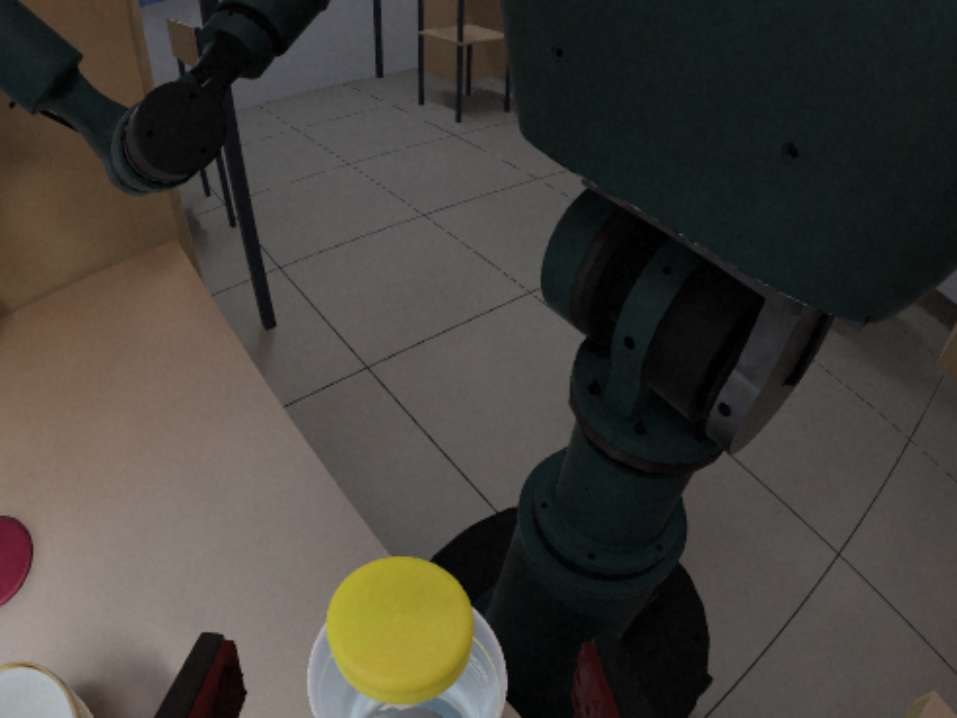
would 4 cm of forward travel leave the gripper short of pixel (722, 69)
yes
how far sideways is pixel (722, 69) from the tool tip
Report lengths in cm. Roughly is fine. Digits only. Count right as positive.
+11
